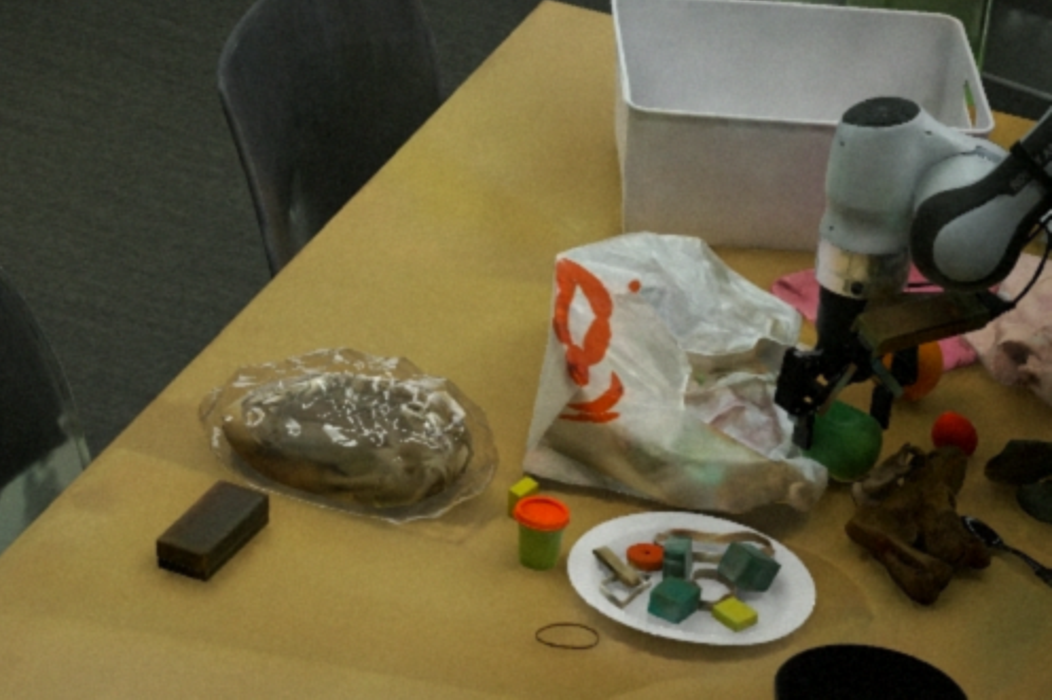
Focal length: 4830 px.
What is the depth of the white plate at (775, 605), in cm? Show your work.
Actual span ≈ 22.6 cm
Edges: (567, 559), (814, 595)
Span in the image = √((814 − 567)² + (595 − 559)²) = 250 px
Distance from the camera = focal length × actual span ÷ span in the image = 4830 × 22.6 ÷ 250 = 436.6 cm
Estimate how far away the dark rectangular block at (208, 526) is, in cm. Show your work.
Actual span ≈ 5.9 cm
Edges: (190, 507), (234, 553)
Span in the image = √((234 − 190)² + (553 − 507)²) = 64 px
Distance from the camera = focal length × actual span ÷ span in the image = 4830 × 5.9 ÷ 64 = 445.3 cm
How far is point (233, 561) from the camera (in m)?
4.399
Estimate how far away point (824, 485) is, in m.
4.516
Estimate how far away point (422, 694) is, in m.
4.226
